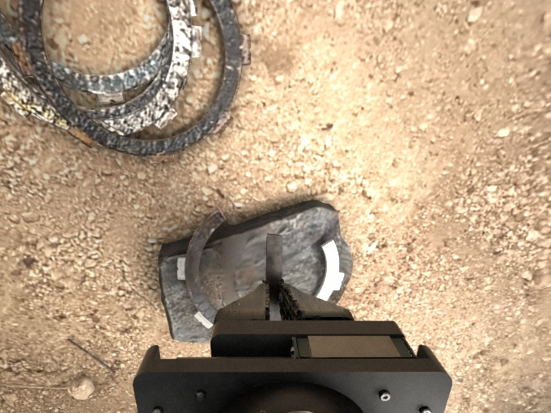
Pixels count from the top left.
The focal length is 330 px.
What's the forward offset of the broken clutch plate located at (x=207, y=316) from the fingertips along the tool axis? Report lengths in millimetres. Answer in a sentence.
The approach depth from the fingertips to the broken clutch plate located at (x=207, y=316) is about 20 mm.
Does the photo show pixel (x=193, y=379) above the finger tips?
No.
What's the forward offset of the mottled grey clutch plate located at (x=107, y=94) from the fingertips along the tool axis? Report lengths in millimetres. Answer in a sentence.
The approach depth from the fingertips to the mottled grey clutch plate located at (x=107, y=94) is about 33 mm.
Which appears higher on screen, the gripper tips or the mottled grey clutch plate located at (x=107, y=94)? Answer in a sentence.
In the picture, the mottled grey clutch plate located at (x=107, y=94) appears higher than the gripper tips.
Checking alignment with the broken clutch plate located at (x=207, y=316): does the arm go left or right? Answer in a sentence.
Relative to the end effector, the broken clutch plate located at (x=207, y=316) falls on the left.
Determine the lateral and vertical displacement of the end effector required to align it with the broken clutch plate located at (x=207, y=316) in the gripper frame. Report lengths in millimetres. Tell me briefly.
Move 46 mm left and 34 mm down.
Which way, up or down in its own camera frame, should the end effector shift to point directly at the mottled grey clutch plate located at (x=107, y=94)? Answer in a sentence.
In the camera picture, the vertical way to aim at the mottled grey clutch plate located at (x=107, y=94) is up.
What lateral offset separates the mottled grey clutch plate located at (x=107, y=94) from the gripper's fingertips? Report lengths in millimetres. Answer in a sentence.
The lateral shift required before the jaws line up with the mottled grey clutch plate located at (x=107, y=94) is 99 mm left.
